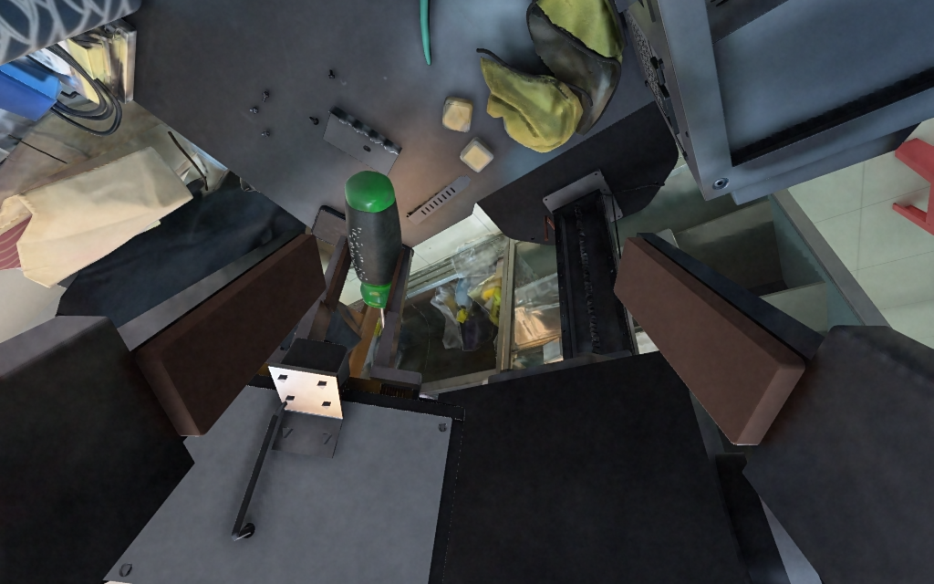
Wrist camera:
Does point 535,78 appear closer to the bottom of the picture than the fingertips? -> No.
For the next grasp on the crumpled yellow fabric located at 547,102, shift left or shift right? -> My answer: right.
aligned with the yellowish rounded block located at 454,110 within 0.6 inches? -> no
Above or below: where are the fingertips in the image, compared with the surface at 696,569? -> The fingertips appear above the surface at 696,569 in the image.
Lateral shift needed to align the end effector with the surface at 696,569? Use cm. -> I'd say 16.7 centimeters to the right.
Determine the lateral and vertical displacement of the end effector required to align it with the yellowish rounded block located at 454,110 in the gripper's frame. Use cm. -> Go 2.0 centimeters to the left and 3.5 centimeters up.
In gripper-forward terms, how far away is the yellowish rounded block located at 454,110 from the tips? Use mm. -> 358 millimeters from the fingertips.
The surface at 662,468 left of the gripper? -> no
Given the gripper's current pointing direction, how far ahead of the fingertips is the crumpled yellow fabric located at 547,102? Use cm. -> It's 30.2 centimeters.
